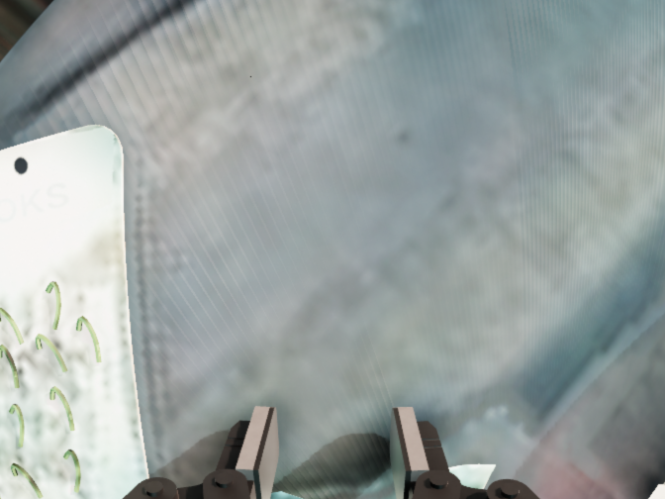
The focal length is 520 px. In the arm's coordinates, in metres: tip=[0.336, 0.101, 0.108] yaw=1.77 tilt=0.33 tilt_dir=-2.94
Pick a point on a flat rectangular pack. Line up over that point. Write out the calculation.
Flat rectangular pack: at (49, 339)
Where the gripper would land: (334, 431)
Error right in the image ≈ -0.109 m
Error up in the image ≈ 0.030 m
Image right, in the arm's axes = (cos(yaw), sin(yaw)) = (cos(1.77), sin(1.77)) = (-0.198, 0.980)
Image up, in the arm's axes = (-sin(yaw), cos(yaw)) = (-0.980, -0.198)
Move = error right × image right + error up × image up = -0.109 × (-0.198, 0.980) + 0.030 × (-0.980, -0.198) = (-0.008, -0.113) m
New position = tip + move = (0.336, 0.101) + (-0.008, -0.113) = (0.328, -0.012) m
Distance to move = √((-0.008)² + (-0.113)²) = 0.113 m
Lined up already (within 0.02 m)? 0.113 ≥ 0.02, so no
